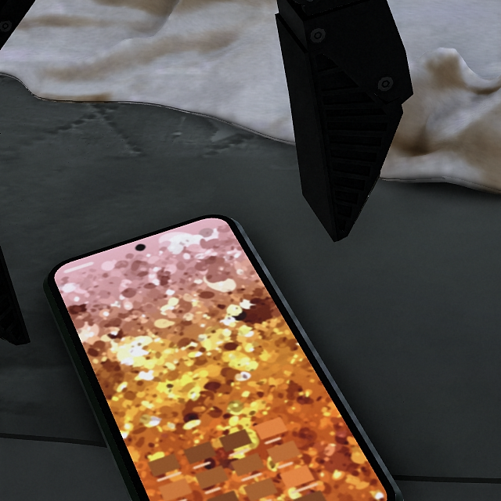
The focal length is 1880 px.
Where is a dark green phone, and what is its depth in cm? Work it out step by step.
Position in the image: (221, 381)
Edge pixels: (102, 435), (313, 347)
Apparent size = √((313 - 102)² + (435 - 347)²) = 229 px
Physical size ≈ 6.7 cm
Distance from the camera = focal length · physical size / apparent size = 1880 · 6.7 / 229 = 55.0 cm
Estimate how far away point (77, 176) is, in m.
0.662
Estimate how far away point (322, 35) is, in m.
0.509
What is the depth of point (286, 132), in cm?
65.7
